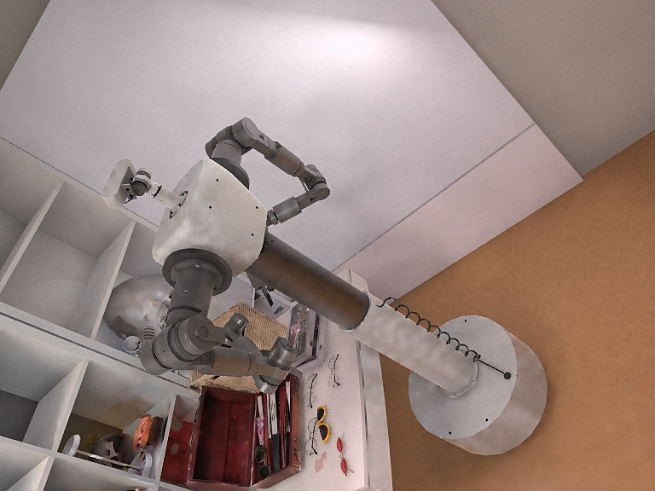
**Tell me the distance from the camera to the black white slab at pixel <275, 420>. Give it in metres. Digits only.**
1.91

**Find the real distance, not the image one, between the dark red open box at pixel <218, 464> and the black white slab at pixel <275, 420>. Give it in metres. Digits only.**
0.26

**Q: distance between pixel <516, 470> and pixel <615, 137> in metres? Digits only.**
1.50

